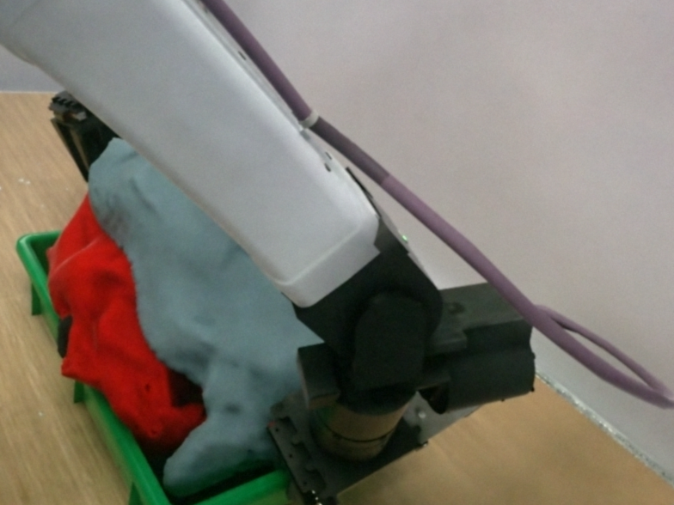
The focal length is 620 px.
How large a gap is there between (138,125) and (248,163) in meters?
0.044

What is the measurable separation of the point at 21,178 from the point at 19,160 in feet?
0.186

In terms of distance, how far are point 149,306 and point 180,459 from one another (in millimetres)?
118

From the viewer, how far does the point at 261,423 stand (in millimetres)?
451

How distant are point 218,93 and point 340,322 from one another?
0.400ft

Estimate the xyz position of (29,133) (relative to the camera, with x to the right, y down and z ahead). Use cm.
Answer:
(-49.0, -19.0, 96.4)

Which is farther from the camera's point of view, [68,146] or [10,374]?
[68,146]

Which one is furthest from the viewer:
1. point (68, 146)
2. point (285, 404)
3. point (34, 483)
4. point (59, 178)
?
point (59, 178)

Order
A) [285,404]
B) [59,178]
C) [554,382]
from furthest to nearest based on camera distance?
[59,178] > [554,382] > [285,404]

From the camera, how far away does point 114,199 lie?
49.5 cm

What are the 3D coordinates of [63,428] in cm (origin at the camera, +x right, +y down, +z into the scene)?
(-23.4, 15.1, 52.1)

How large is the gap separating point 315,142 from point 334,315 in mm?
80

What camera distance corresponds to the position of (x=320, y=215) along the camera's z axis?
0.857ft

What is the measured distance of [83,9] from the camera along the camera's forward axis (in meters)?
0.192

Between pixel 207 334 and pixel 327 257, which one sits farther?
pixel 207 334

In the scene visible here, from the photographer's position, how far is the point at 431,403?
0.384m

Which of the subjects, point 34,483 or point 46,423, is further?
point 46,423

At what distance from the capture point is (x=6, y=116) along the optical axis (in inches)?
39.11

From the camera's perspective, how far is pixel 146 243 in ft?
1.574

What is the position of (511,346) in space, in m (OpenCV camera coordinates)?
(0.098, 0.053, 0.359)

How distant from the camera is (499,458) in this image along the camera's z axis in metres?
0.642

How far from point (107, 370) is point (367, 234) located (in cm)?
28.6

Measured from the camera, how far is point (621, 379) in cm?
25.2
